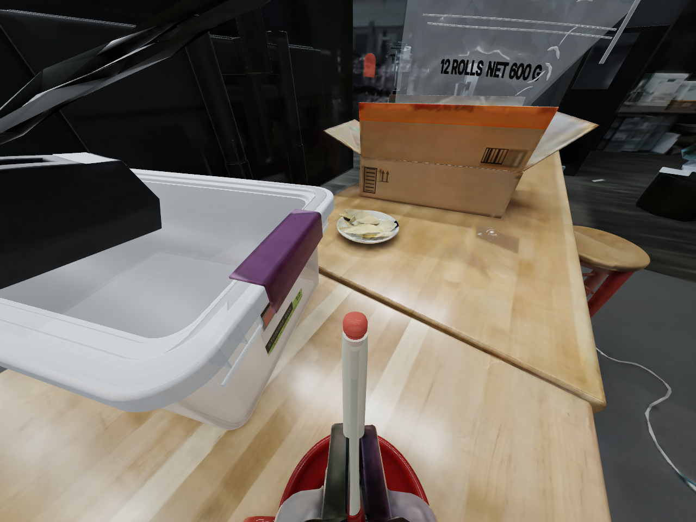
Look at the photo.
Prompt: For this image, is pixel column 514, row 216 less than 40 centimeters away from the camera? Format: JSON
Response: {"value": false}

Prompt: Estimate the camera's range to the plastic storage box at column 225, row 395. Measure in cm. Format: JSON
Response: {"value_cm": 18}

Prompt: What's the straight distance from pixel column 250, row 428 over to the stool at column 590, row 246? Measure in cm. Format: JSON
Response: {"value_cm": 142}

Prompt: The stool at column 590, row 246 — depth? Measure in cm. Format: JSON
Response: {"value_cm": 99}

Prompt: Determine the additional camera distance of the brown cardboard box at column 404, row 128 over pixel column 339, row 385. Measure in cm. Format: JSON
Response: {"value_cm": 25}

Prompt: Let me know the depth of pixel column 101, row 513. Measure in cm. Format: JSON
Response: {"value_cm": 18}

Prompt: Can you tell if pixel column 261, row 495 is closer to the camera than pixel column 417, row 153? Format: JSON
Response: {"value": true}

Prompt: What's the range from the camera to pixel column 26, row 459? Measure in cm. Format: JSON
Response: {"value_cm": 21}

